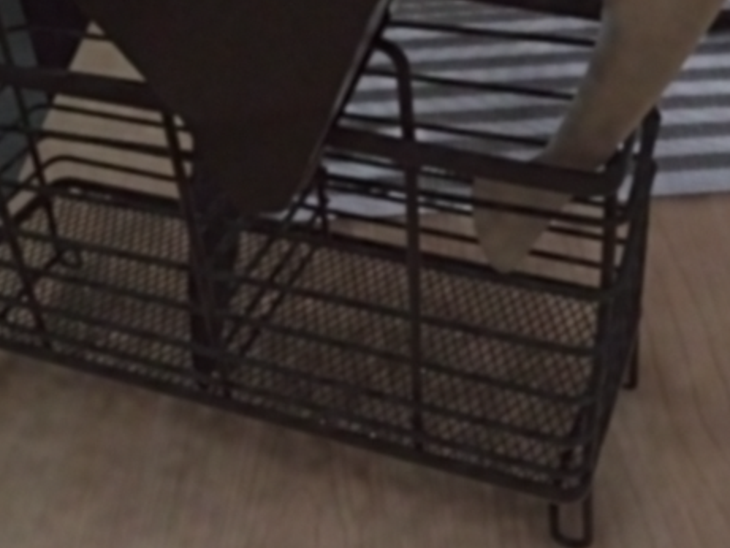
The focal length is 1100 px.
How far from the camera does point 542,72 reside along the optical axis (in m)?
0.482

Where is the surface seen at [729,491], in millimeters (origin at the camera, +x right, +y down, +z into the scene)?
(100, 59, 303)

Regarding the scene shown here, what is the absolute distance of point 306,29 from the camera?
19.0cm

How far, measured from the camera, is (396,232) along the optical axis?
404 mm

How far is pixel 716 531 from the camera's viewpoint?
0.294 meters

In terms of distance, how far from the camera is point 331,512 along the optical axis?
0.307 m

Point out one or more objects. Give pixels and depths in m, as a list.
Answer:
- black wire cutlery holder [600, 398]: 0.264 m

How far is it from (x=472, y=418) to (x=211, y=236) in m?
0.090

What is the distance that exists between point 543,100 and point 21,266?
247 millimetres

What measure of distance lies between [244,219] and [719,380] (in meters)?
0.154

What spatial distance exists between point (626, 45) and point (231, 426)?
0.213m

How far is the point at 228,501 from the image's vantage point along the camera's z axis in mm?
313

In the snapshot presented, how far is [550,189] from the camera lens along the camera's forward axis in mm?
209

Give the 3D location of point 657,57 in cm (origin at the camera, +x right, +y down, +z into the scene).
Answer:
(4.1, -3.0, 15.3)

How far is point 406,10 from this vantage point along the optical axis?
0.538 meters
